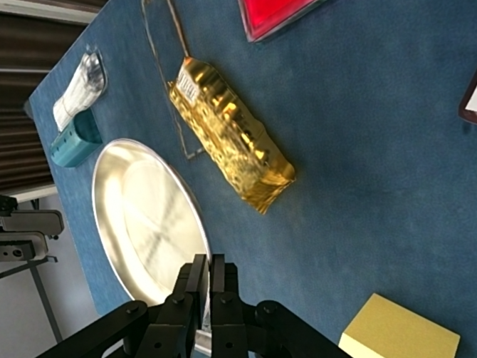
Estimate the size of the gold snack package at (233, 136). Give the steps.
Real size ≈ 16.4 cm
Edges: (182, 64), (276, 196)
Apparent size = √((276 - 182)² + (196 - 64)²) = 162 px
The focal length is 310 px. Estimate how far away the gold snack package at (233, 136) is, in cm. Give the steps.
Depth = focal length × real size / apparent size = 310 × 16.4 / 162 = 31.4 cm
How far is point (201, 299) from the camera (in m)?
0.148
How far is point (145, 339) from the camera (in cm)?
10.5
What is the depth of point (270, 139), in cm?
31.1
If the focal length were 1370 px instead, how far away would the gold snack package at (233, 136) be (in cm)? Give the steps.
Depth = focal length × real size / apparent size = 1370 × 16.4 / 162 = 138.7 cm
